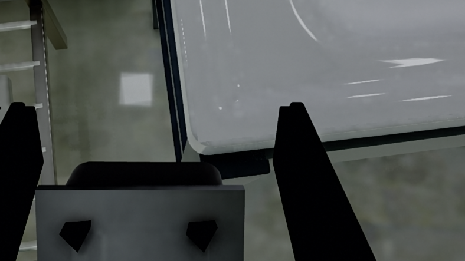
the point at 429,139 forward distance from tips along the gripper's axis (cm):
13.1
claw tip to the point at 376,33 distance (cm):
20.0
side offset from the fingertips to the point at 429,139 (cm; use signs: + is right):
16.0
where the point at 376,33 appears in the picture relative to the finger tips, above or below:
above
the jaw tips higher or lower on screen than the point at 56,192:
higher
